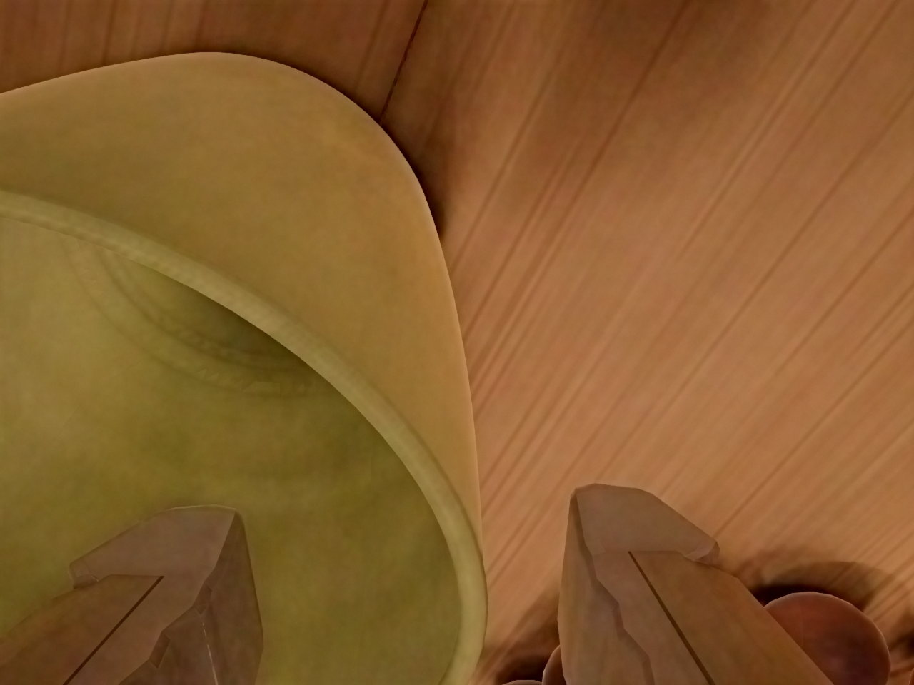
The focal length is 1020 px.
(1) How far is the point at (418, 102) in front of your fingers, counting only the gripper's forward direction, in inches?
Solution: 2.1 inches
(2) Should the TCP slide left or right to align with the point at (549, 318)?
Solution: Right
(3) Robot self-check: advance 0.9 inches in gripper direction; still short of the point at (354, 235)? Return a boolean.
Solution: False
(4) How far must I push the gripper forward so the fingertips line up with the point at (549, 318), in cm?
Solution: 5.0 centimetres
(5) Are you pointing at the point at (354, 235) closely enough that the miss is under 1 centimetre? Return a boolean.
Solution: False
